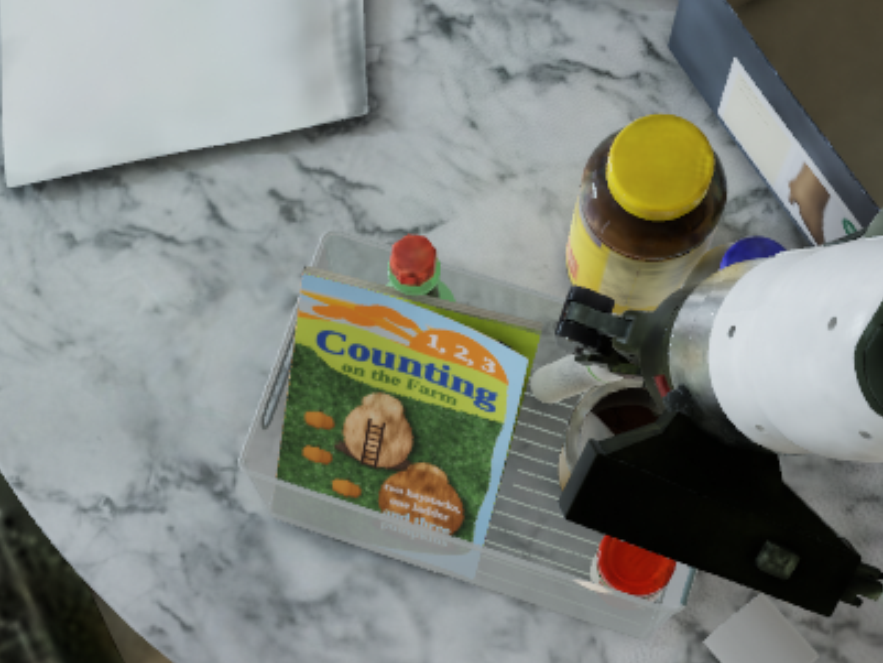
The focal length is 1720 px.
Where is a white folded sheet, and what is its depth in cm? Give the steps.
Pixel: (225, 18)
Opposite edges: (2, 79), (363, 35)
Size in the image = sqrt((363 - 2)**2 + (79 - 35)**2) = 364 px
Physical size ~ 24.0 cm
Distance = focal length * physical size / size in the image = 1720 * 24.0 / 364 = 113.4 cm
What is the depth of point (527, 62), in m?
1.116
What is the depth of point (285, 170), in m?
1.115
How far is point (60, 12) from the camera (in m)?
1.142
